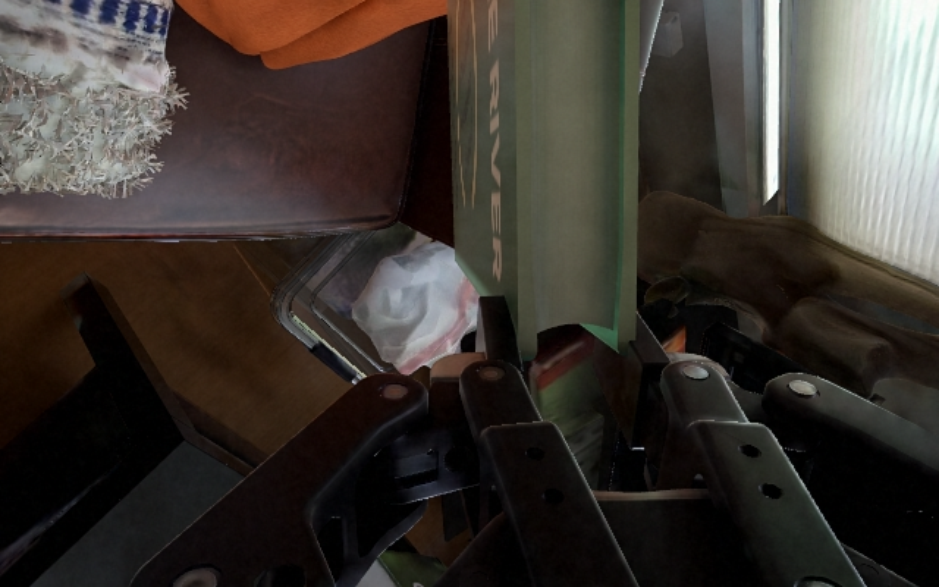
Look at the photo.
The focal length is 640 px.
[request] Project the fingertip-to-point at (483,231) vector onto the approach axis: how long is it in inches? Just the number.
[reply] 2.0
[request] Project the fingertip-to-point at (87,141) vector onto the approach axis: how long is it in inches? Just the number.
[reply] 12.5
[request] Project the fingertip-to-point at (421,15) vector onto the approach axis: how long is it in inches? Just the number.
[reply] 15.1
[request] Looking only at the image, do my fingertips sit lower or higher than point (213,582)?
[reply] higher
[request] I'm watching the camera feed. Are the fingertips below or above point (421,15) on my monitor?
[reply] below
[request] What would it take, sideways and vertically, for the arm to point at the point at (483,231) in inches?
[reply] left: 0.6, then up: 0.4
